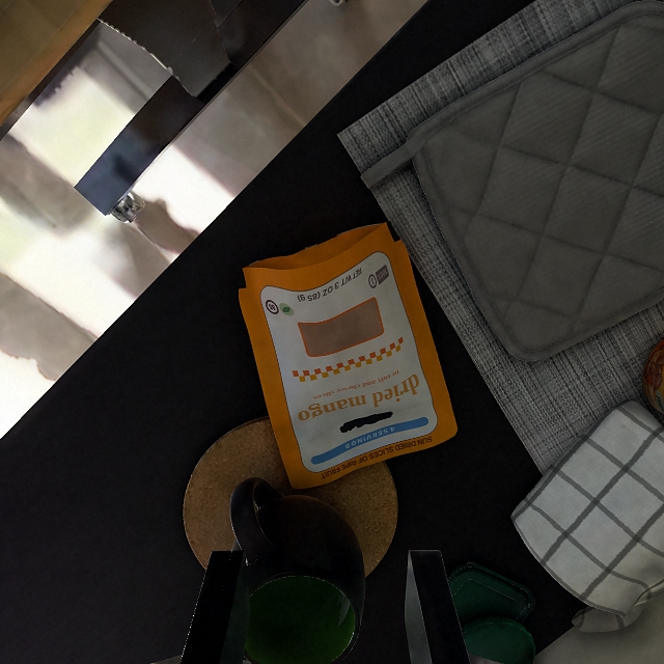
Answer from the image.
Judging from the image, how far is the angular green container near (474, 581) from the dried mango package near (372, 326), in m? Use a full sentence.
From the angular green container near (474, 581) to the dried mango package near (372, 326) it is 0.274 m.
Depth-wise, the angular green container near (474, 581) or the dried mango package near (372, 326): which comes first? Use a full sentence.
Out of the angular green container near (474, 581) and the dried mango package near (372, 326), closest to the camera is the dried mango package.
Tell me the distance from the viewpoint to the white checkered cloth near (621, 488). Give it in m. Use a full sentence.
Along the camera's viewing axis, the white checkered cloth near (621, 488) is 0.465 m out.
